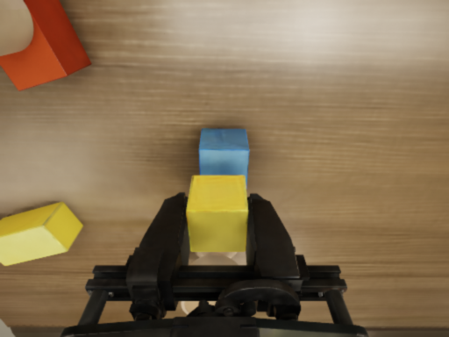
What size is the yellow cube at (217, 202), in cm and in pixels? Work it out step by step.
True span ≈ 4.0 cm
Edge pixels: (217, 175), (217, 251)
Span in pixels = 251 − 175 = 76 px
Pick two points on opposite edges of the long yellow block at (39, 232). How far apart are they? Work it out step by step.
True span ≈ 3.9 cm
Edge pixels: (33, 209), (45, 256)
Span in pixels = √((45 − 33)² + (256 − 209)²) = 49 px
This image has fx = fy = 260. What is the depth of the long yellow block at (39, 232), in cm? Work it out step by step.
Distance from the camera = focal length × true span / span in pixels = 260 × 3.9 / 49 = 20.7 cm
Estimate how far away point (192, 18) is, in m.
0.14
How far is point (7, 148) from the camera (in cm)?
18.4
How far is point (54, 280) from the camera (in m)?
0.27
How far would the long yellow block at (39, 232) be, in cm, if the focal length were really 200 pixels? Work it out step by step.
Distance from the camera = focal length × true span / span in pixels = 200 × 3.9 / 49 = 15.9 cm
